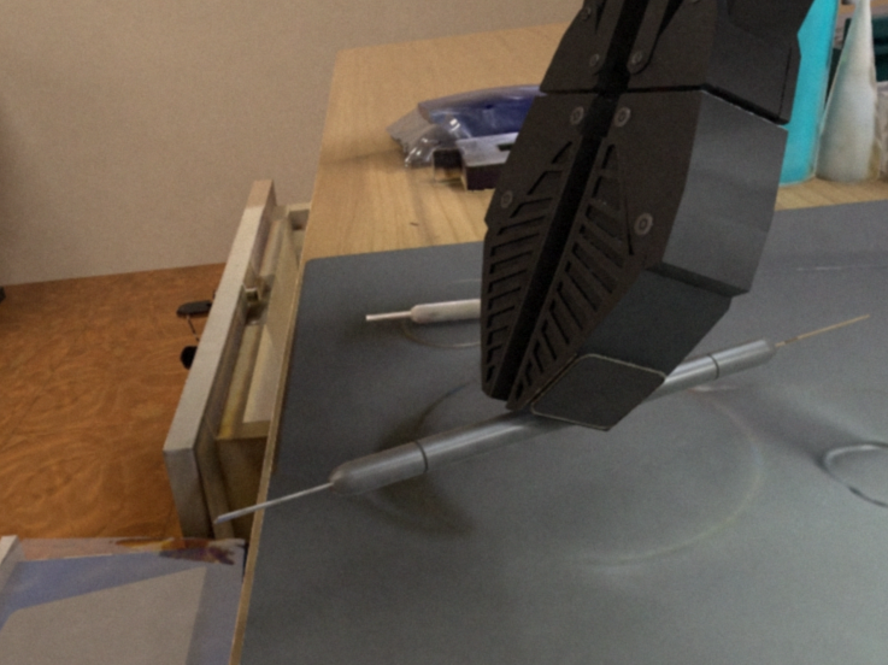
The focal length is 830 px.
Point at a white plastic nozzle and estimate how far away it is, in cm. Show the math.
Position in the image: (856, 109)
Endpoints: (845, 181), (869, 12)
Size in pixels = √((869 - 845)² + (181 - 12)²) = 171 px
Actual size ≈ 8.5 cm
Depth = focal length · actual size / size in pixels = 830 · 8.5 / 171 = 41.3 cm
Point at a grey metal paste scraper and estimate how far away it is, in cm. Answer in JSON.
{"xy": [450, 451], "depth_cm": 18.8}
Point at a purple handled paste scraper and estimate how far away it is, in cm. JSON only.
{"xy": [425, 317], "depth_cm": 34.5}
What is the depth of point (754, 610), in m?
0.193
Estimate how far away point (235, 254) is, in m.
0.570
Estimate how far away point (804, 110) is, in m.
0.436
